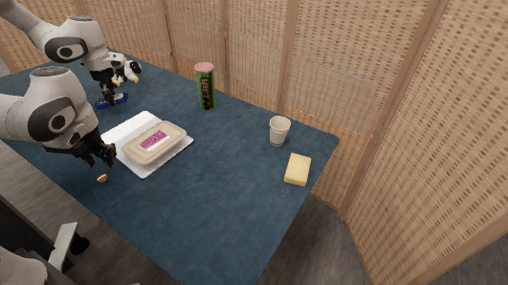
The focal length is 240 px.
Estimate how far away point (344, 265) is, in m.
1.29
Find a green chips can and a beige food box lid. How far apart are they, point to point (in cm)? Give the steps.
Green chips can: pixel (203, 78), depth ≈ 97.8 cm
Beige food box lid: pixel (168, 126), depth ≈ 91.4 cm
Offset in the image plane ≈ 22.3 cm
Depth offset = 97.8 − 91.4 = 6.4 cm
Distance = √(offset in the image plane² + depth offset²) = √(22.3² + 6.4²) = 23.2 cm
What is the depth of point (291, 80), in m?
1.20
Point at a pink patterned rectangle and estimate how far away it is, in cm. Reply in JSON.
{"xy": [158, 140], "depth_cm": 85.7}
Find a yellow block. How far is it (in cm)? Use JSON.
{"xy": [298, 171], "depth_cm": 82.4}
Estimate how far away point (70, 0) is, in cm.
147.7
